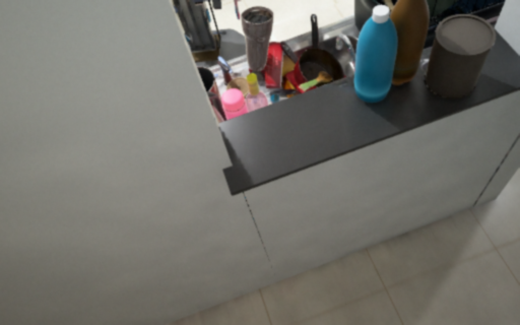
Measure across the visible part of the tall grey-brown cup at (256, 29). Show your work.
True size ≈ 23.4 cm
Opposite edges: (256, 6), (256, 70)
Apparent size = 70 - 6 = 64 px
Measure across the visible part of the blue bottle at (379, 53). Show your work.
True size ≈ 9.8 cm
Opposite edges: (356, 51), (395, 55)
Apparent size = √((395 - 356)² + (55 - 51)²) = 39 px
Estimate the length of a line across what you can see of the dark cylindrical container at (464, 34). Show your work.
True size ≈ 14.2 cm
Opposite edges: (432, 45), (483, 67)
Apparent size = √((483 - 432)² + (67 - 45)²) = 56 px
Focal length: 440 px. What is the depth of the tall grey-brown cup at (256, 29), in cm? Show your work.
Depth = focal length × true size / apparent size = 440 × 23.4 / 64 = 160.9 cm
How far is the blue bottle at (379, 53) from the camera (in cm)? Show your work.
Depth = focal length × true size / apparent size = 440 × 9.8 / 39 = 110.6 cm
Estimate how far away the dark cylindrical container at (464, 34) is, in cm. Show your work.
Depth = focal length × true size / apparent size = 440 × 14.2 / 56 = 111.6 cm
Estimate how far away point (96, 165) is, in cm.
104.2
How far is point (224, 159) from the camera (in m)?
1.199
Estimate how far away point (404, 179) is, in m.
1.709
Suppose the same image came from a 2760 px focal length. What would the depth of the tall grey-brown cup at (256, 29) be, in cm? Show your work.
Depth = focal length × true size / apparent size = 2760 × 23.4 / 64 = 1009.1 cm
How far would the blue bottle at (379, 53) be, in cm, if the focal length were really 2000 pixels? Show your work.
Depth = focal length × true size / apparent size = 2000 × 9.8 / 39 = 502.6 cm
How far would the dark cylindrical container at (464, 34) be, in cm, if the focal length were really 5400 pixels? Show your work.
Depth = focal length × true size / apparent size = 5400 × 14.2 / 56 = 1369.3 cm
